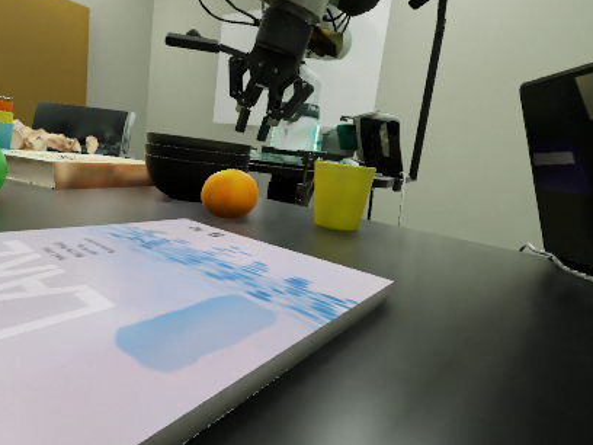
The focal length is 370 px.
point <294, 298>-point <233, 339> closer to camera:
point <233, 339>
camera depth of the black bowl at pixel <217, 146>:
52 cm
depth at the yellow cup at pixel <346, 210>:
45 cm
Euclidean distance the black bowl at pixel <217, 146> to the yellow cup at pixel <346, 210>:
21 cm
direct distance point <112, 234>–point <439, 431>:
23 cm
3D dist point <303, 234> to point <494, 346>:
25 cm
depth separation point <439, 431> to point <112, 234>:
13 cm
point <140, 167> depth value:
65 cm
